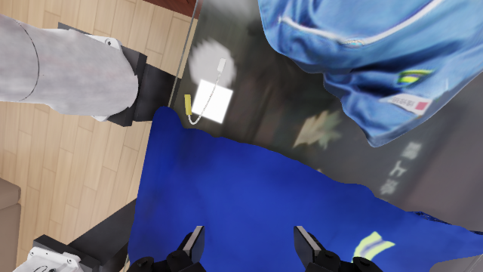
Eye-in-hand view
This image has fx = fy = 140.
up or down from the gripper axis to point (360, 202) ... down
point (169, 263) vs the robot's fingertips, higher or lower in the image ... lower
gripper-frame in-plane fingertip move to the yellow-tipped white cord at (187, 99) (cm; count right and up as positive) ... [-12.6, 19.6]
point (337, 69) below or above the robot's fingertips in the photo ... above
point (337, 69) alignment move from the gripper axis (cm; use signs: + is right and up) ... [14.9, 21.4]
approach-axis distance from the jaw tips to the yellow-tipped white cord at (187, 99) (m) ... 0.152
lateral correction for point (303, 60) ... right
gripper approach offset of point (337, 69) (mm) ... 66
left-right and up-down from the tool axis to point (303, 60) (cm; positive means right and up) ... [10.6, 24.6]
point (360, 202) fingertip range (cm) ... 29.0
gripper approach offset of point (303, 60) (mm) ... 92
